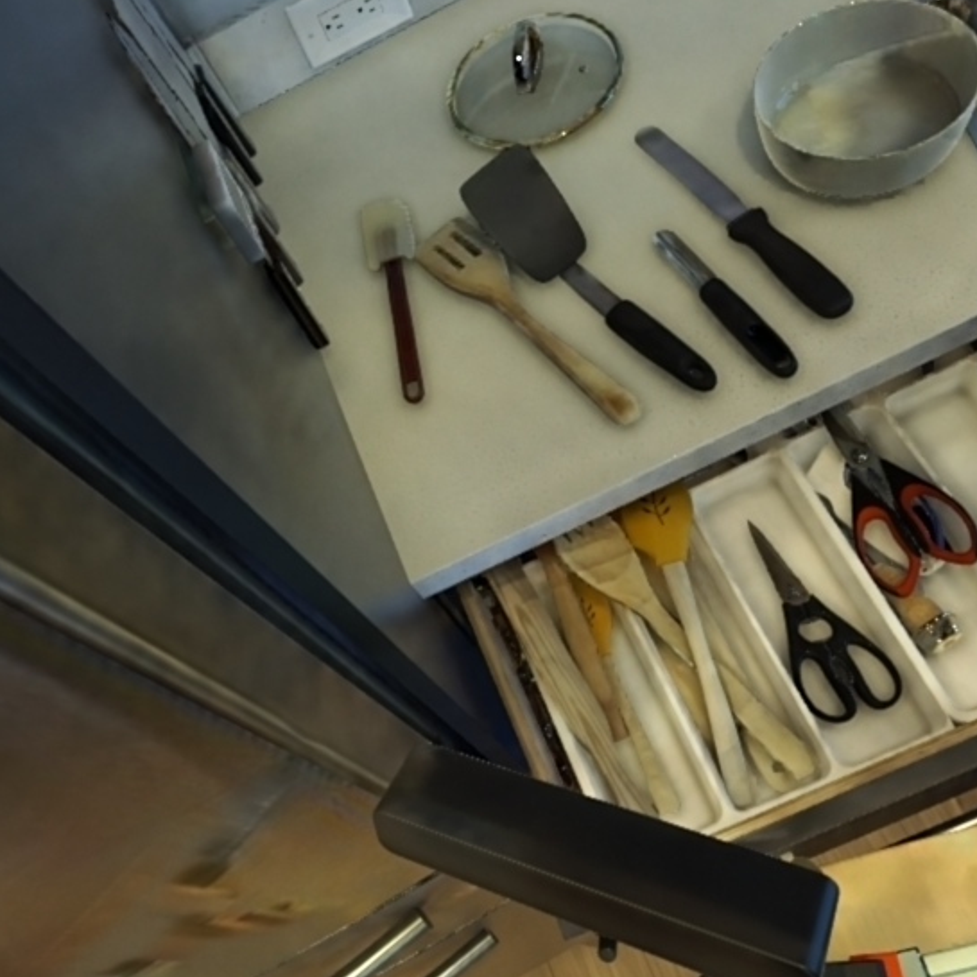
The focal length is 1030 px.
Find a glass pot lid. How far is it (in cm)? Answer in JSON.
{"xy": [497, 95], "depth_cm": 103.0}
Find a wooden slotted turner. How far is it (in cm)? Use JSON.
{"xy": [492, 284], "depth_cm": 94.6}
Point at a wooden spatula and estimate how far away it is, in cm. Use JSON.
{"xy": [565, 687], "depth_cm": 89.6}
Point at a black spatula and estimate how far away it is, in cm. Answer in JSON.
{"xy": [515, 198], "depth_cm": 93.1}
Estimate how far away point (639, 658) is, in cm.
92.3
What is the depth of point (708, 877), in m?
0.372
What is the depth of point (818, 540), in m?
0.907
